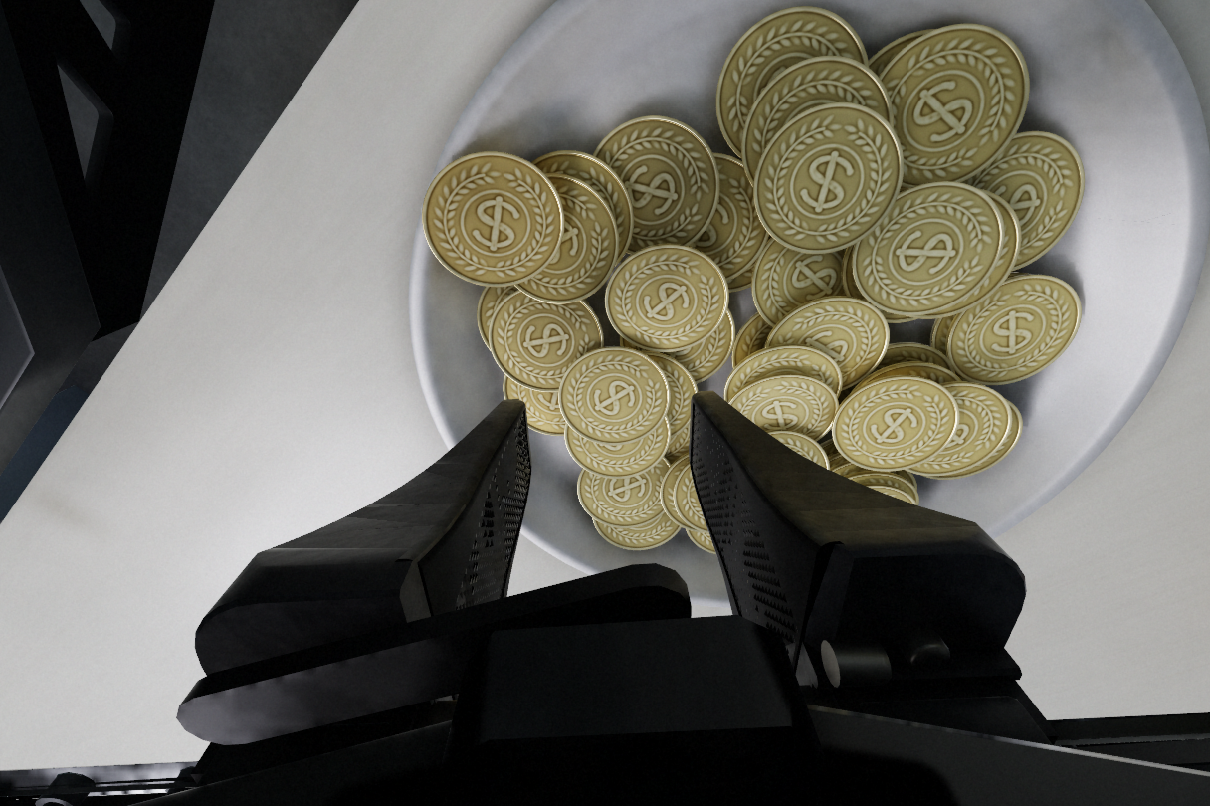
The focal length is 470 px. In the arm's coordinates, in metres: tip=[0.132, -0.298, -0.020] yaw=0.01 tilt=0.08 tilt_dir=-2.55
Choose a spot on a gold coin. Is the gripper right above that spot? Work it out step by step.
Gold coin: at (603, 392)
Going straight down, the gripper lands at: (611, 385)
Offset right in the picture: about -0.003 m
Offset up in the picture: about -0.003 m
Picture right, in the arm's axes = (cos(yaw), sin(yaw)) = (cos(0.01), sin(0.01)) = (1.000, 0.010)
Picture up, in the arm's axes = (-sin(yaw), cos(yaw)) = (-0.010, 1.000)
Move = offset right * picture right + offset up * picture up = -0.003 * (1.000, 0.010) + (-0.003) * (-0.010, 1.000) = (-0.003, -0.003) m
Goal = tip + move = (0.132, -0.298) + (-0.003, -0.003) = (0.129, -0.301) m
Length of the move = sqrt((-0.003)^2 + (-0.003)^2) = 0.004 m
Lined up (within 0.02 m)? 0.004 < 0.02, so yes
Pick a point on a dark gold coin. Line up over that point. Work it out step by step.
Dark gold coin: at (683, 175)
Going straight down, the gripper lands at: (611, 385)
Offset right in the picture: about 0.019 m
Offset up in the picture: about 0.059 m
Picture right, in the arm's axes = (cos(yaw), sin(yaw)) = (cos(0.01), sin(0.01)) = (1.000, 0.010)
Picture up, in the arm's axes = (-sin(yaw), cos(yaw)) = (-0.010, 1.000)
Move = offset right * picture right + offset up * picture up = 0.019 * (1.000, 0.010) + 0.059 * (-0.010, 1.000) = (0.018, 0.059) m
Goal = tip + move = (0.132, -0.298) + (0.018, 0.059) = (0.150, -0.239) m
Length of the move = sqrt(0.018^2 + 0.059^2) = 0.062 m
Lined up already (within 0.02 m)? 0.062 >= 0.02, so no
